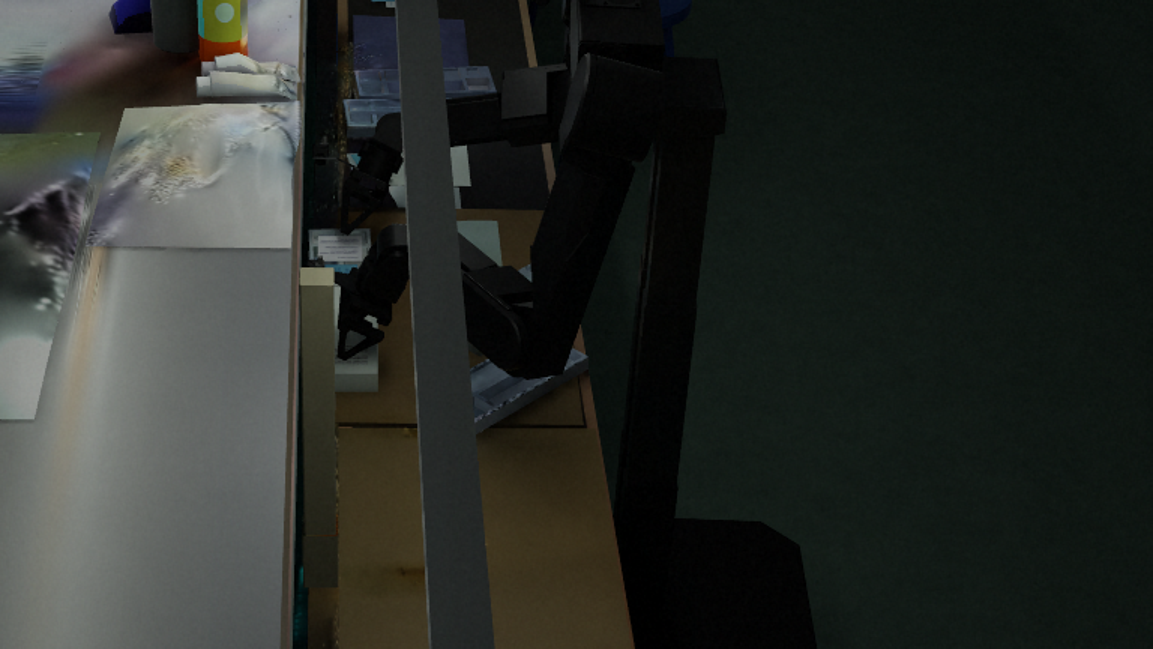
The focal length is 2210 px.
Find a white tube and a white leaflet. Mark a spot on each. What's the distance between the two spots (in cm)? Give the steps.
White tube: at (230, 89), depth ~ 294.7 cm
White leaflet: at (347, 253), depth ~ 351.2 cm
Difference across the image ~ 22.3 cm
Depth difference = 351.2 - 294.7 = 56.5 cm
Straight-line distance = sqrt(difference across the image**2 + depth difference**2) = sqrt(22.3**2 + 56.5**2) = 60.7 cm
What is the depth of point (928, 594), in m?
4.106
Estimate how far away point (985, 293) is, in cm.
500.7
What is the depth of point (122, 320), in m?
2.502
